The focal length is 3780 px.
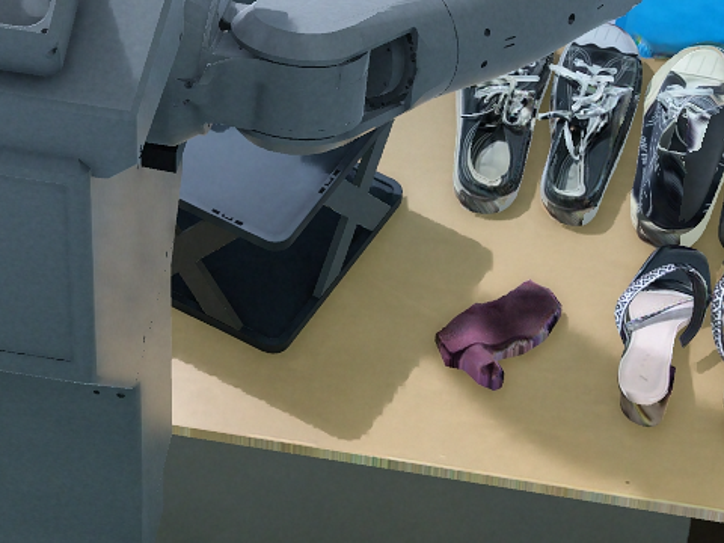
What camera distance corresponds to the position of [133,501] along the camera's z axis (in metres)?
3.62

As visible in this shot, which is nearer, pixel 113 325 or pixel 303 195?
pixel 113 325

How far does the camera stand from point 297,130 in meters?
3.19

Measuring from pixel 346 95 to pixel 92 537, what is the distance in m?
0.68

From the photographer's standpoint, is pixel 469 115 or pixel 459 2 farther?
pixel 469 115

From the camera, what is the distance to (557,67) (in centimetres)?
410.9

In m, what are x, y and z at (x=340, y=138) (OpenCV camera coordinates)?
(-0.019, -0.114, 3.217)

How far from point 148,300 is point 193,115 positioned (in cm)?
30.7

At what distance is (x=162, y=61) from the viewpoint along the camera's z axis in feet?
9.90

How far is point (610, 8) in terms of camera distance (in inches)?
135.91

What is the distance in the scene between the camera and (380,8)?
323.2 cm

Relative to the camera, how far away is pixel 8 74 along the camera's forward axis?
297.0cm

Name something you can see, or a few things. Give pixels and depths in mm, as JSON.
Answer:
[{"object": "purple cloth", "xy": [475, 326], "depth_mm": 3907}, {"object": "black high top sneaker", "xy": [677, 156], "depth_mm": 3914}]

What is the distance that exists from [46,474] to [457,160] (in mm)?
671

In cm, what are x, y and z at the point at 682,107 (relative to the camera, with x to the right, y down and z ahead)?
(33.8, -17.2, 397.9)

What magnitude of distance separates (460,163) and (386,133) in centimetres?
15.6

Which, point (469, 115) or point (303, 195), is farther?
point (469, 115)

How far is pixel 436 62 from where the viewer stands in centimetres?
327.0
